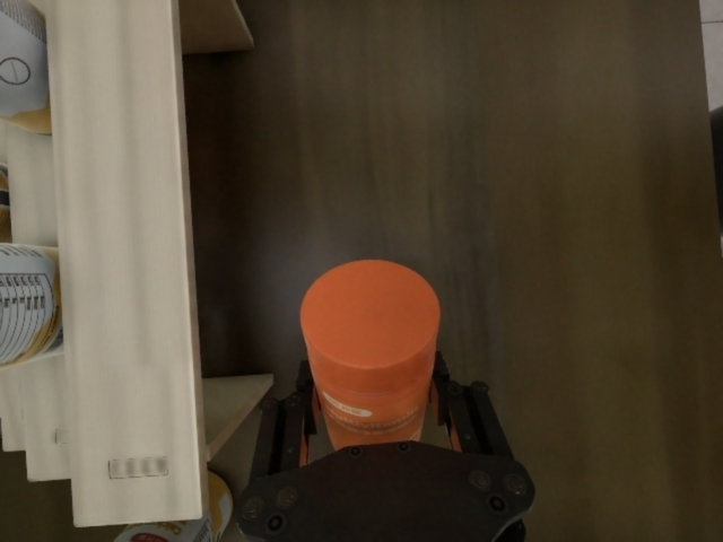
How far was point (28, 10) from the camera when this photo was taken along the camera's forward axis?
0.479ft

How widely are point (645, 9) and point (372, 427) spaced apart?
1.195 feet

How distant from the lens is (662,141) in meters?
0.27

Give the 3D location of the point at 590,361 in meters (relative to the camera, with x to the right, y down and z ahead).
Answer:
(0.173, 0.069, 0.269)

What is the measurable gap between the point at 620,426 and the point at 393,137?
0.28m

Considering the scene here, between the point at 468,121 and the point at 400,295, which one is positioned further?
the point at 468,121

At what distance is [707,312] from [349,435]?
294 millimetres

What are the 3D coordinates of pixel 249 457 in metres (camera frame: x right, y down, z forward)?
(-0.084, 0.141, 0.267)

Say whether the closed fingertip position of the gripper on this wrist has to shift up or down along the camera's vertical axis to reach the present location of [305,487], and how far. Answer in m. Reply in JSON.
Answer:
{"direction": "down", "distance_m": 0.021}

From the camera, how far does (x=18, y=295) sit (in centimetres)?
13.2

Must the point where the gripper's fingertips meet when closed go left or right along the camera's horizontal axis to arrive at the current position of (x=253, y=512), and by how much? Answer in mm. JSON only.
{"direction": "left", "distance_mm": 37}

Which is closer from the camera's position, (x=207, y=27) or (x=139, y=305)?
(x=139, y=305)

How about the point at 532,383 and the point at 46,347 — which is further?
the point at 532,383

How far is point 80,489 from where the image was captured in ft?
0.48

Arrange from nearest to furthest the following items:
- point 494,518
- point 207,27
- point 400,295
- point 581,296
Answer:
point 494,518
point 400,295
point 207,27
point 581,296

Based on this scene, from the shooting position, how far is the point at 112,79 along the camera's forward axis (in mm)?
149

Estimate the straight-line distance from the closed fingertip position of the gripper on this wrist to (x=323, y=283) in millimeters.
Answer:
59

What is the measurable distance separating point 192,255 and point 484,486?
0.14 meters

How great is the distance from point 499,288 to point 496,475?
179mm

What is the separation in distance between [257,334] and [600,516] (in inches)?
11.51

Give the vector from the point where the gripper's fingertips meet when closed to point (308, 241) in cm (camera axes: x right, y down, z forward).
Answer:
(-4.5, -6.9, 9.3)

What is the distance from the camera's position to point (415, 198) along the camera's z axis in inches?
10.65

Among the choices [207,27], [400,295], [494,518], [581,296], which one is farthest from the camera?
[581,296]

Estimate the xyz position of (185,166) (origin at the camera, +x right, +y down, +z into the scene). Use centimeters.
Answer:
(-7.5, -4.5, 15.3)

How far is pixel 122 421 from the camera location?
0.482 ft

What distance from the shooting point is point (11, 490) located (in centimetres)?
26.6

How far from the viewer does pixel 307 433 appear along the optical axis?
151 mm
